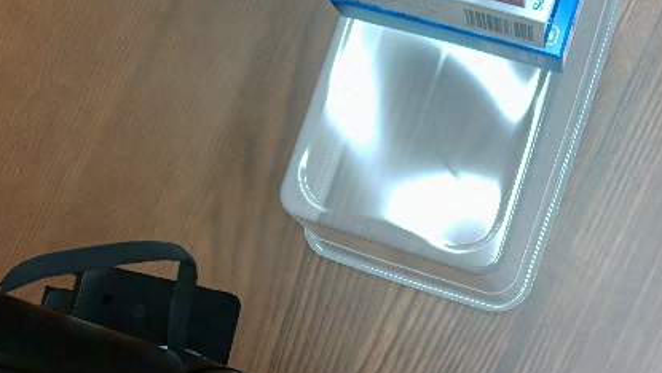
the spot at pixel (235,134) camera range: 58.0 cm
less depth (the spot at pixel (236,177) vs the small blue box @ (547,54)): the small blue box @ (547,54)
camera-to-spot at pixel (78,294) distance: 33.5 cm
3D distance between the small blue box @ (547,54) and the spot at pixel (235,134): 22.5 cm
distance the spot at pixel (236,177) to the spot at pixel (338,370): 13.0 cm
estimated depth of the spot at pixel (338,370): 54.2 cm
